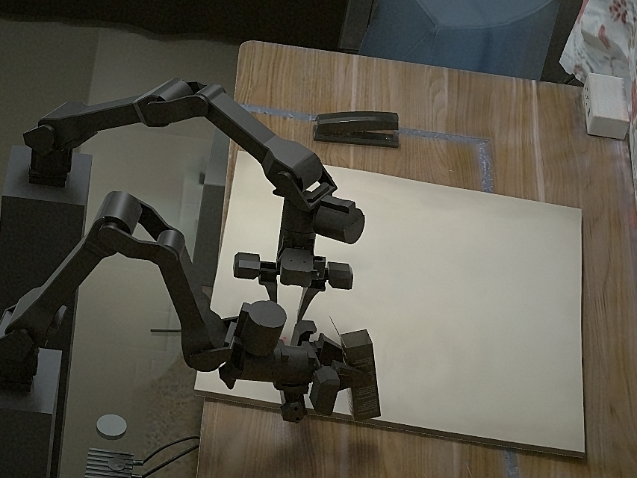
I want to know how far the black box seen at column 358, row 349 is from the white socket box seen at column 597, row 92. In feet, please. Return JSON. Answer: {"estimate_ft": 3.5}
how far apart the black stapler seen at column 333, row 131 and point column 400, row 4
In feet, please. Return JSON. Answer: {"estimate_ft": 4.6}
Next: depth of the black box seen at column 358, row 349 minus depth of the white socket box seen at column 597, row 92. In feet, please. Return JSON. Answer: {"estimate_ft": -2.7}
